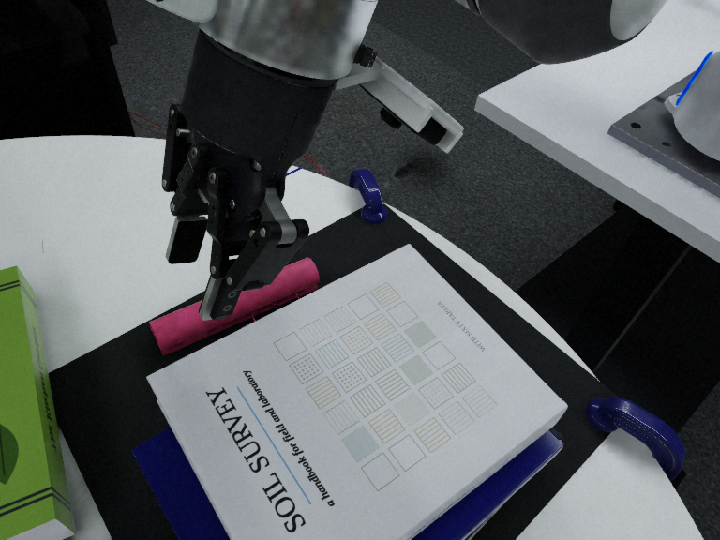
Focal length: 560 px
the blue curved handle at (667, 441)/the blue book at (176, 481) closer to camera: the blue book
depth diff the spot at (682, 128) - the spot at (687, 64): -19.8 cm
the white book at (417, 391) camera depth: 39.4 cm
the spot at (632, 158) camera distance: 74.7 cm
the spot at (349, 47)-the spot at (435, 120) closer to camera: the spot at (349, 47)
